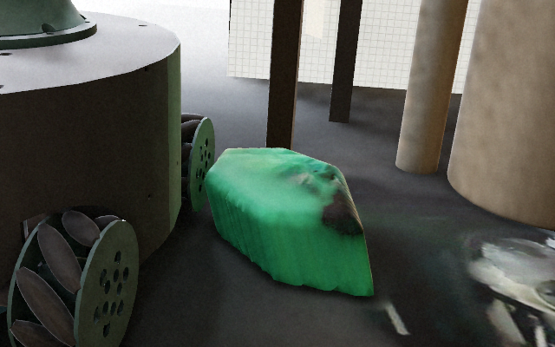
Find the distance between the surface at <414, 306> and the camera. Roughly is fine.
about 26 inches
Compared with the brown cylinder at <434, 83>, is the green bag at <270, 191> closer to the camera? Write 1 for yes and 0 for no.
1
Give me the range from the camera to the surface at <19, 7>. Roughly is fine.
about 23 inches
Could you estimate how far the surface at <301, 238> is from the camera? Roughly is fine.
about 26 inches
